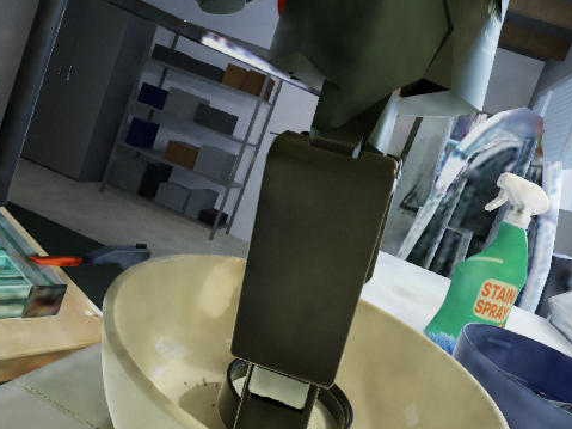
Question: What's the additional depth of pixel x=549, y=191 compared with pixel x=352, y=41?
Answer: 115.2 centimeters

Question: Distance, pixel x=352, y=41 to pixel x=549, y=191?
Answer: 138.2 centimeters

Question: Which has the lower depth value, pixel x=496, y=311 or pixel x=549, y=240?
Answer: Pixel x=496, y=311

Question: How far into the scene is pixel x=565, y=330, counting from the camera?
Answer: 95.6 centimeters

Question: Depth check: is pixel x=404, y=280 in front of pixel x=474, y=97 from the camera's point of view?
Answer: No

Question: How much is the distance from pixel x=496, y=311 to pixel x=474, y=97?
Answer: 56.7 centimeters

